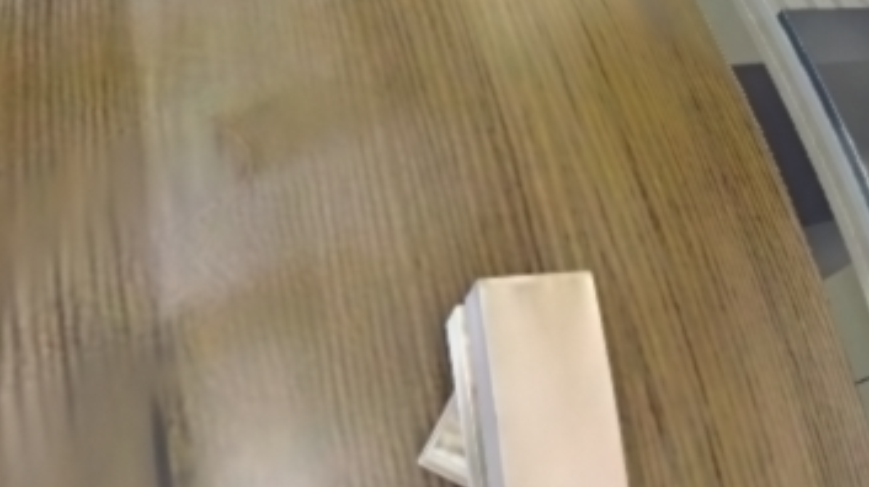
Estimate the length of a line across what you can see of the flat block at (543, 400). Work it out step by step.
True span ~ 3.1 cm
Endpoints: (480, 408), (612, 392)
Span in pixels = sqrt((612 - 480)**2 + (408 - 392)**2) = 133 px
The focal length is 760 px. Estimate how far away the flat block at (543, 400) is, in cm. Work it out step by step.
Distance from the camera = focal length * true span / span in pixels = 760 * 3.1 / 133 = 17.7 cm
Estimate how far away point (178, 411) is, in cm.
21.6
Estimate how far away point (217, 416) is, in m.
0.216
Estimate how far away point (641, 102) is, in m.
0.268
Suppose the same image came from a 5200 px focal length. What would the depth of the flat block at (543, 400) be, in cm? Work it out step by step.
Distance from the camera = focal length * true span / span in pixels = 5200 * 3.1 / 133 = 121.2 cm
